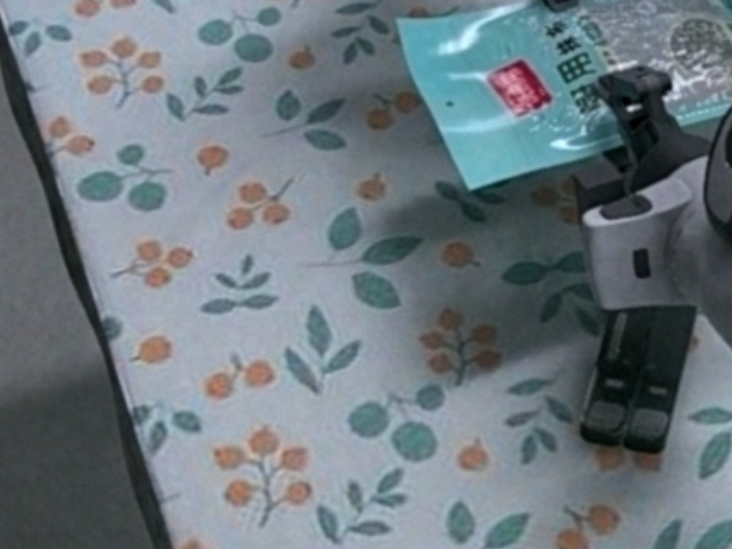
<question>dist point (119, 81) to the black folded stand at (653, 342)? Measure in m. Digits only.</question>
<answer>0.51</answer>
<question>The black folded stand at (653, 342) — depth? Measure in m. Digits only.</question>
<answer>1.42</answer>
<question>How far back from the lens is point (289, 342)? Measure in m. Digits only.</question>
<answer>1.47</answer>
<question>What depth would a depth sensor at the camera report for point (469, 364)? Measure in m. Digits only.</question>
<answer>1.44</answer>
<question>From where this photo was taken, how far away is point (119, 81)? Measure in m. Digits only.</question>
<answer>1.66</answer>
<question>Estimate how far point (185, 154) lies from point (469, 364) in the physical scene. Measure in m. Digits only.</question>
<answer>0.31</answer>
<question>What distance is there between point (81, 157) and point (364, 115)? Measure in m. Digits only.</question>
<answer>0.23</answer>
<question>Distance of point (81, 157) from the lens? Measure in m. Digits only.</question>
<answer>1.61</answer>
